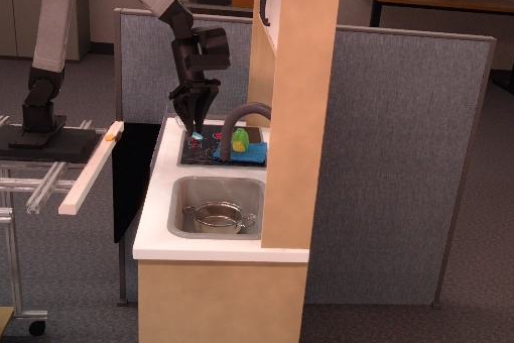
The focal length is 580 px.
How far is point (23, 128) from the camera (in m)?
1.230
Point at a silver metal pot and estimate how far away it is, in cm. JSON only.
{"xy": [220, 212], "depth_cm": 114.8}
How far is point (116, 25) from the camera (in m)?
1.474
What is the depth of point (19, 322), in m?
1.668
